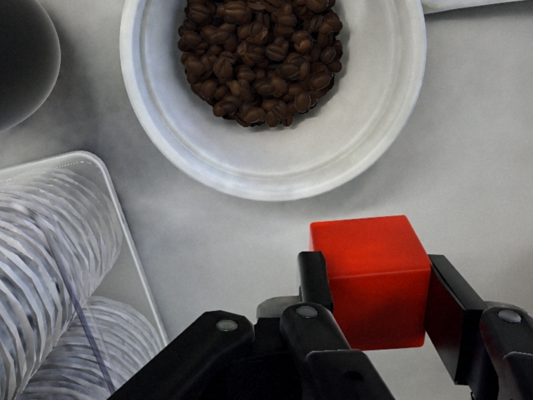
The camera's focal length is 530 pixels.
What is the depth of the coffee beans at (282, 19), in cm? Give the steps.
Actual size ≈ 1.5 cm
Opposite edges: (272, 21), (298, 16)
Size in pixels = √((298 − 272)² + (21 − 16)²) = 26 px
Distance from the camera = focal length × actual size / size in pixels = 530 × 1.5 / 26 = 30.6 cm
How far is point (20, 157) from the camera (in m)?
0.350
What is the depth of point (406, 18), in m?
0.257
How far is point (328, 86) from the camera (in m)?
0.303
